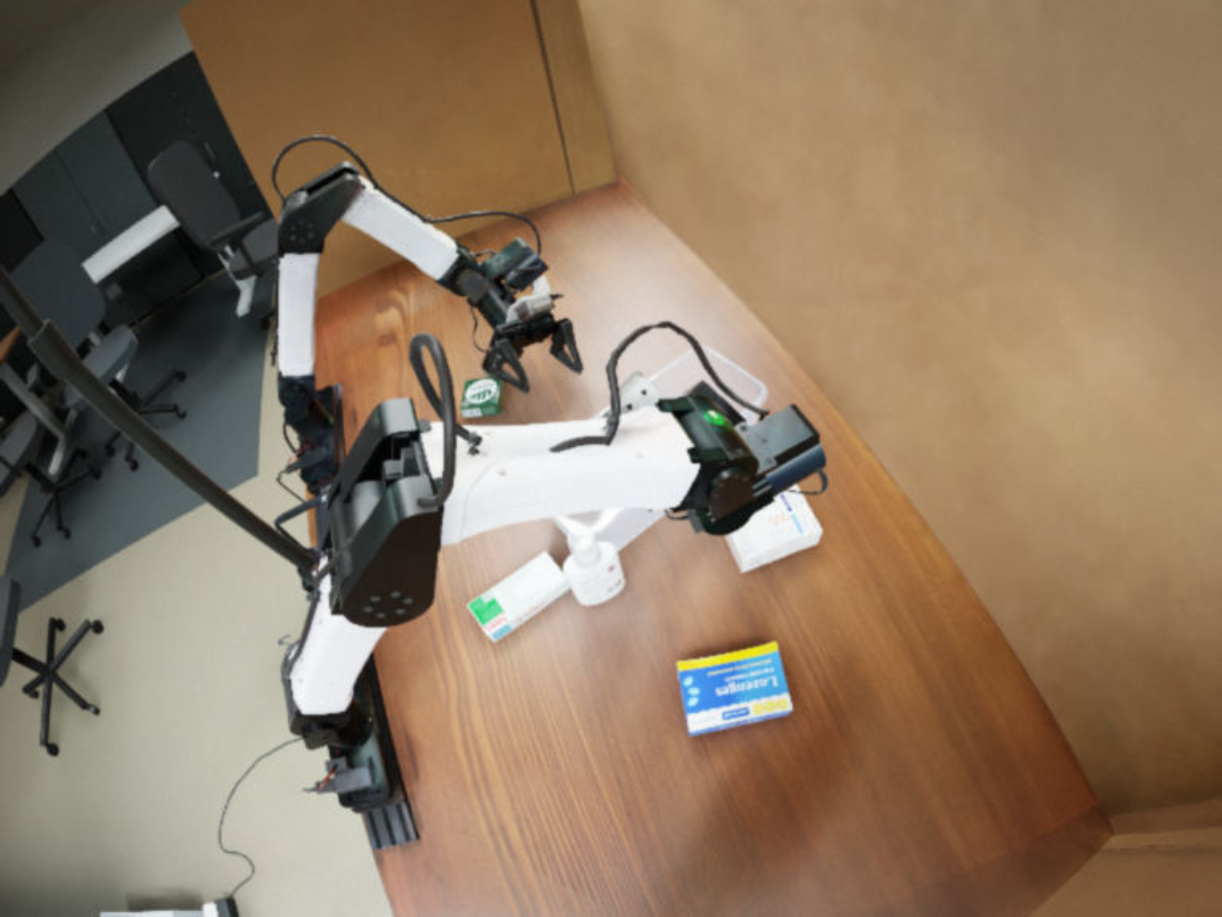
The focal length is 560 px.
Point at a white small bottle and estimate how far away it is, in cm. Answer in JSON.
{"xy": [597, 577], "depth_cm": 60.6}
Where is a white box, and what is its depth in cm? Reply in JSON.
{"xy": [546, 588], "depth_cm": 65.7}
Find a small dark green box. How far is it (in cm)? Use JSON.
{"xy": [487, 395], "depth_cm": 86.0}
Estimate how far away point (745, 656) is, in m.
0.569
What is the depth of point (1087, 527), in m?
0.376
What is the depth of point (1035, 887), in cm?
36.3
